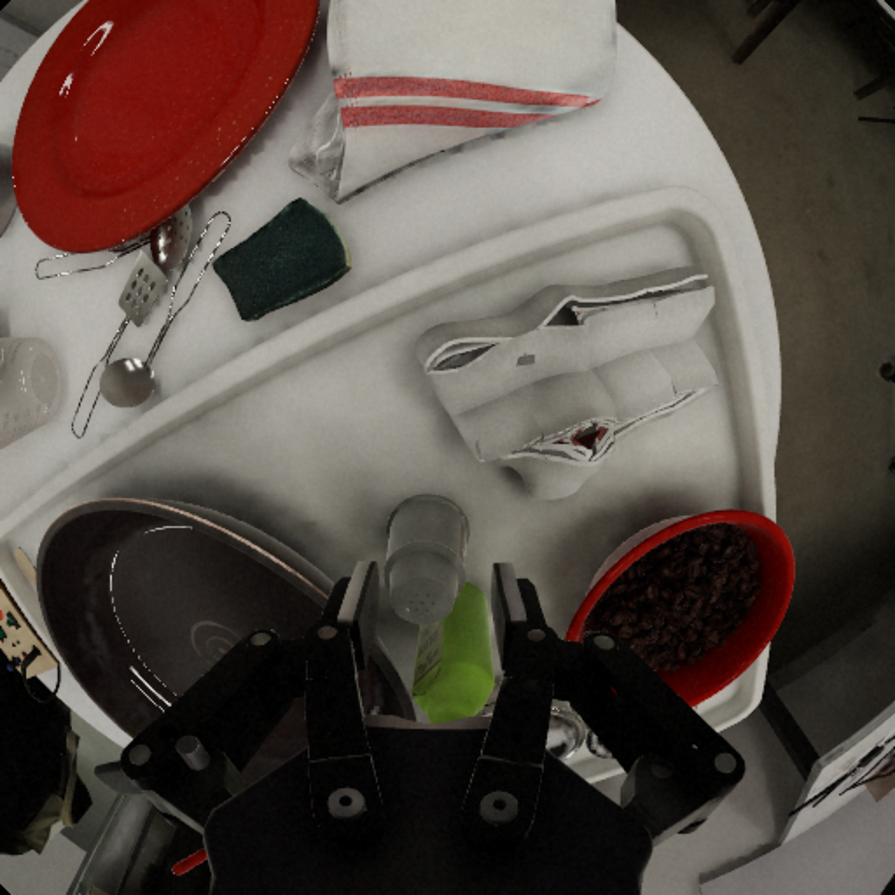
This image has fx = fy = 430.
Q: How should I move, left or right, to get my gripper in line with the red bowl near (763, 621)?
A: Right
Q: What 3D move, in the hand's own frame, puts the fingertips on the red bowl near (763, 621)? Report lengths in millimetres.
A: Right: 219 mm, then down: 85 mm, then forward: 44 mm
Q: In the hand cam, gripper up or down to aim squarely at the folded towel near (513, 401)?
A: Up
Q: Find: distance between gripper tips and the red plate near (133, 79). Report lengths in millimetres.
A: Around 361 mm
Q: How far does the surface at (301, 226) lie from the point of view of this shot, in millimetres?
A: Around 188 mm
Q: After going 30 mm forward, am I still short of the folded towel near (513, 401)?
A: Yes
